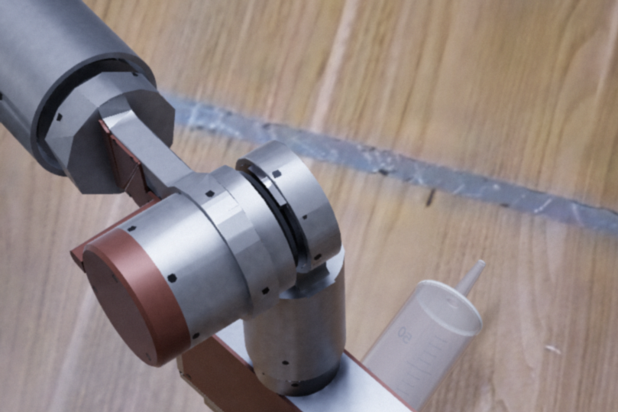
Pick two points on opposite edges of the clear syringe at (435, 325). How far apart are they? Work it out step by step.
Real size ≈ 4.7 cm
Edge pixels: (404, 301), (467, 349)
Size in pixels = √((467 - 404)² + (349 - 301)²) = 79 px
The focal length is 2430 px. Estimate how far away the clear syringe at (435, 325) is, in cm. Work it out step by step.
Depth = focal length × real size / size in pixels = 2430 × 4.7 / 79 = 144.6 cm
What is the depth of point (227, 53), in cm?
160.1
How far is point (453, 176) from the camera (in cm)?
157.9
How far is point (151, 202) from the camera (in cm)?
115.1
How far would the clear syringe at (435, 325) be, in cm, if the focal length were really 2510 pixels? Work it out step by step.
Depth = focal length × real size / size in pixels = 2510 × 4.7 / 79 = 149.3 cm
